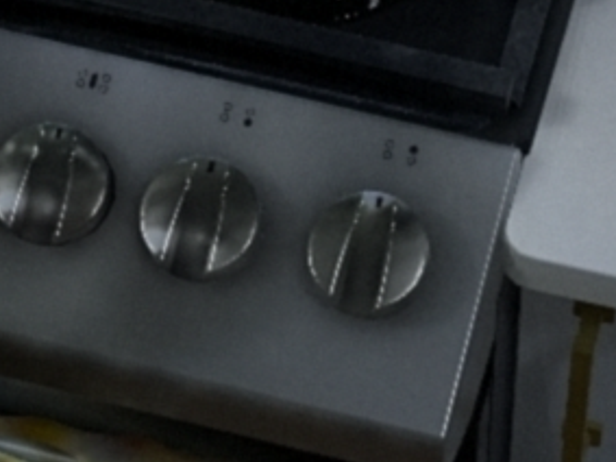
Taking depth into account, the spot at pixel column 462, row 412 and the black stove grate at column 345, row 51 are 0.17 metres apart.
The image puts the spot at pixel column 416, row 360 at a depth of 1.72 metres.
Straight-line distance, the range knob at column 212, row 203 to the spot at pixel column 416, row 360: 0.11 metres.
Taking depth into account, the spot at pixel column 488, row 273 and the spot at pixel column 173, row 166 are 0.14 metres apart.
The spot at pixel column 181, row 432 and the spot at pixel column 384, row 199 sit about 0.25 metres from each other.
